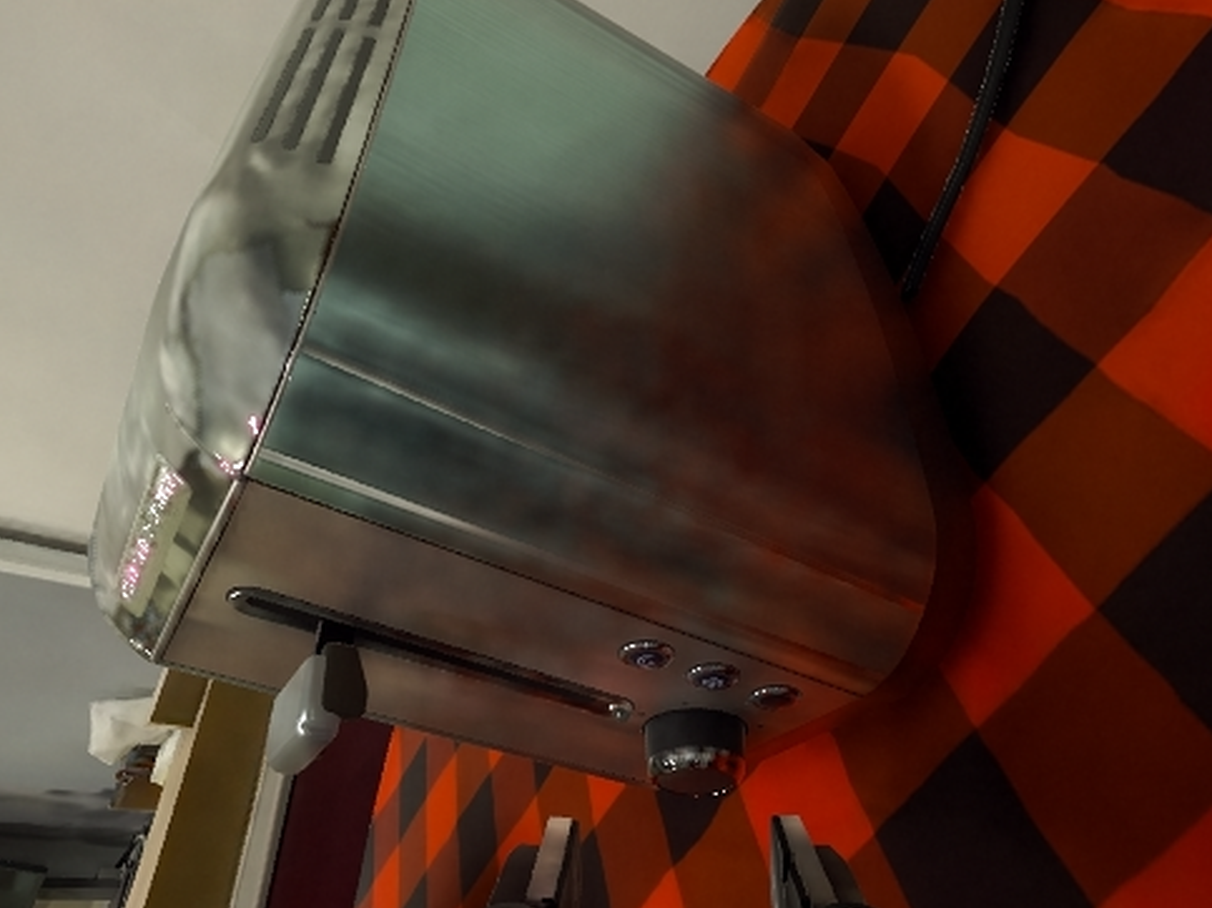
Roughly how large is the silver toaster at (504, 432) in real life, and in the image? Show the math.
True size ≈ 17.7 cm
Edges: (178, 235), (920, 684)
Size in the image = √((920 - 178)² + (684 - 235)²) = 867 px
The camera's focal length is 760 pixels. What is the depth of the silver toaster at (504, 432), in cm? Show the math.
Depth = focal length · true size / size in the image = 760 · 17.7 / 867 = 15.5 cm
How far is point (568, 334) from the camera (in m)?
0.143
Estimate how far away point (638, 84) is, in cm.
22.4
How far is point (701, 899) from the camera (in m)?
0.237
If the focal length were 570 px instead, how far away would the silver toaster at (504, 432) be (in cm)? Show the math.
Depth = focal length · true size / size in the image = 570 · 17.7 / 867 = 11.6 cm
